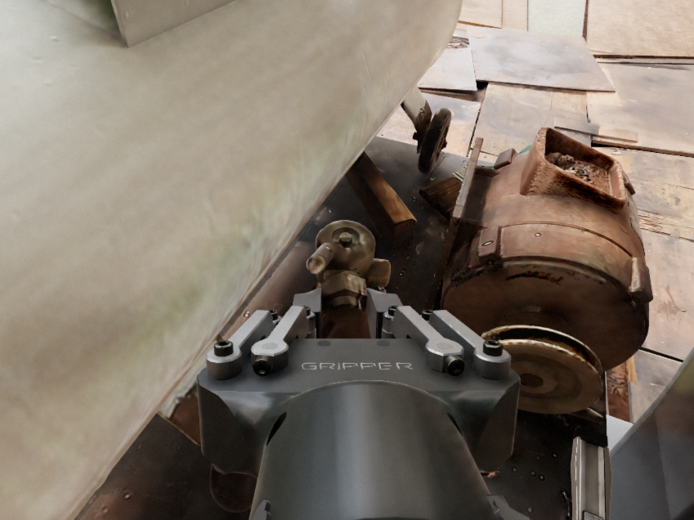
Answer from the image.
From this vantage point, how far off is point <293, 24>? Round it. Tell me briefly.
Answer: About 0.29 meters from the camera.
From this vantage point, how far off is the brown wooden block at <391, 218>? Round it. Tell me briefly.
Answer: About 0.57 meters from the camera.
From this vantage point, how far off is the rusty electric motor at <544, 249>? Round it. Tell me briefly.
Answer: About 0.35 meters from the camera.
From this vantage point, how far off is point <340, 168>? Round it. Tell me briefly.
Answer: About 0.39 meters from the camera.
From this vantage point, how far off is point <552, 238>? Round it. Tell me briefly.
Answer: About 0.36 meters from the camera.
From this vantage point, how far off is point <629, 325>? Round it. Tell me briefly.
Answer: About 0.36 meters from the camera.
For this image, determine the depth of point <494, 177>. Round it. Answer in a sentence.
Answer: Point <494, 177> sits about 0.46 meters away.
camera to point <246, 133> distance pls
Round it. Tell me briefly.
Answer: Close to 0.25 meters.
